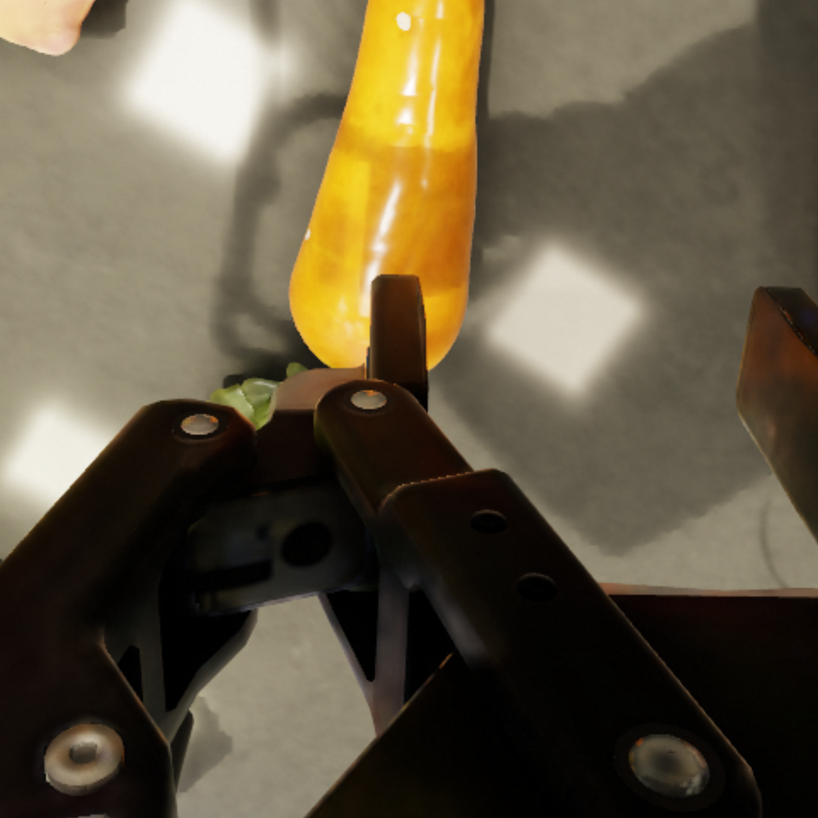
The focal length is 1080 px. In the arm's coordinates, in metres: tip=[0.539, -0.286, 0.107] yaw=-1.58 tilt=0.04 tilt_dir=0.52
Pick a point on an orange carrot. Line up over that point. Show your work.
Orange carrot: at (377, 217)
Where the gripper would land: (513, 160)
Gap right in the image ≈ -0.032 m
Gap up in the image ≈ -0.004 m
Image right, in the arm's axes = (cos(yaw), sin(yaw)) = (cos(-1.58), sin(-1.58)) = (-0.009, -1.000)
Image up, in the arm's axes = (-sin(yaw), cos(yaw)) = (1.000, -0.009)
Move = gap right × image right + gap up × image up = -0.032 × (-0.009, -1.000) + (-0.004) × (1.000, -0.009) = (-0.004, 0.032) m
Target = tip + move = (0.539, -0.286) + (-0.004, 0.032) = (0.535, -0.254) m
Distance to move = √((-0.004)² + 0.032²) = 0.032 m
Already lined up (within 0.02 m)? 0.032 ≥ 0.02, so no
